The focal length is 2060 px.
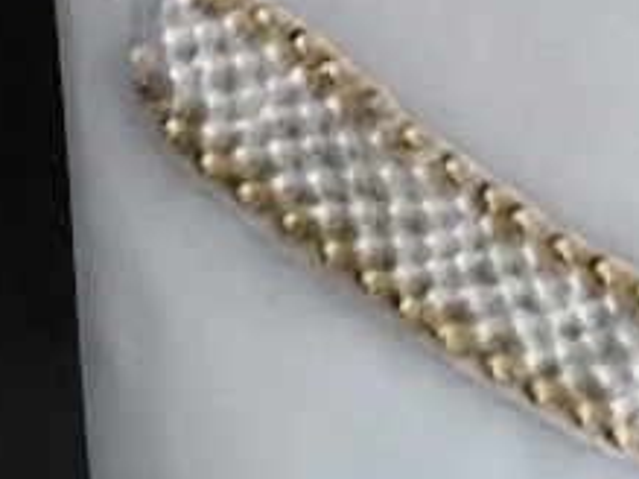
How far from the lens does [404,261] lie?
27.4 centimetres

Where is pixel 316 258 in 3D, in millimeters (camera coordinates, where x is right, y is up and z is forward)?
(0, -3, 279)

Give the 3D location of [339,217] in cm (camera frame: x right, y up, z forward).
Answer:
(0.3, 0.3, 27.7)

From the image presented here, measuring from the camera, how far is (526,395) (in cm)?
27.9

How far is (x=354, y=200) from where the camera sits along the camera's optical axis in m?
0.27

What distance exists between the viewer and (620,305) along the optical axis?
0.889 ft

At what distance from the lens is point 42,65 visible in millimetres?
771

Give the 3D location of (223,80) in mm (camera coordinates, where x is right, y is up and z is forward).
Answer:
(-13, 21, 276)

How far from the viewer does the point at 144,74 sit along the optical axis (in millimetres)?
273

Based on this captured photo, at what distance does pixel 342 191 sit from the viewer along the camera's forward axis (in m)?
0.28

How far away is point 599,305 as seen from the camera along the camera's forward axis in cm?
27.6

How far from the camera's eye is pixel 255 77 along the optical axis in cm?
27.6
